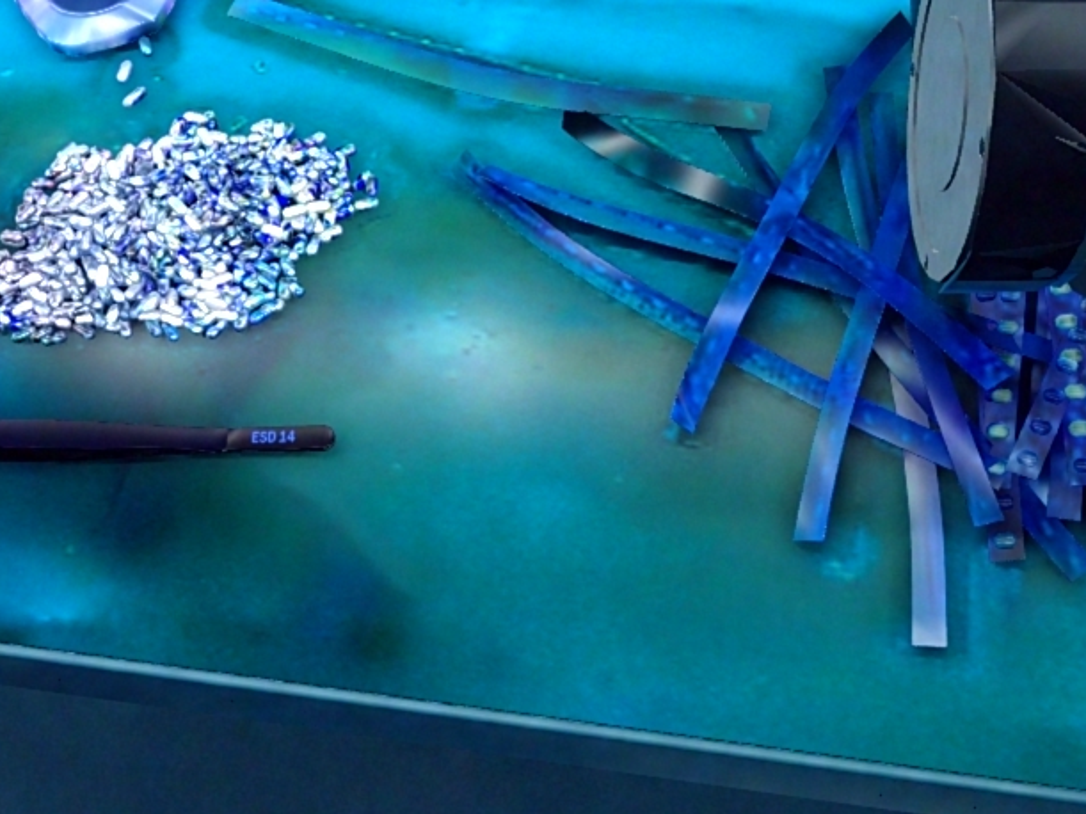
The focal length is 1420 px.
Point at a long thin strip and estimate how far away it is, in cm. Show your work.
Pixel: (338, 39)
Edges: (241, 20), (767, 129)
Size in the image = √((767 − 241)² + (129 − 20)²) = 537 px
Actual size ≈ 18.1 cm
Depth = focal length × actual size ÷ size in the image = 1420 × 18.1 ÷ 537 = 47.9 cm
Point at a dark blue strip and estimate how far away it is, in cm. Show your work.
Pixel: (1035, 518)
Edges: (1020, 499), (1084, 573)
Size in the image = √((1084 − 1020)² + (573 − 499)²) = 98 px
Actual size ≈ 2.6 cm
Depth = focal length × actual size ÷ size in the image = 1420 × 2.6 ÷ 98 = 37.7 cm
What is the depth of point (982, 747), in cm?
35.9
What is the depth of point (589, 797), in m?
1.128
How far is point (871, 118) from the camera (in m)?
0.446
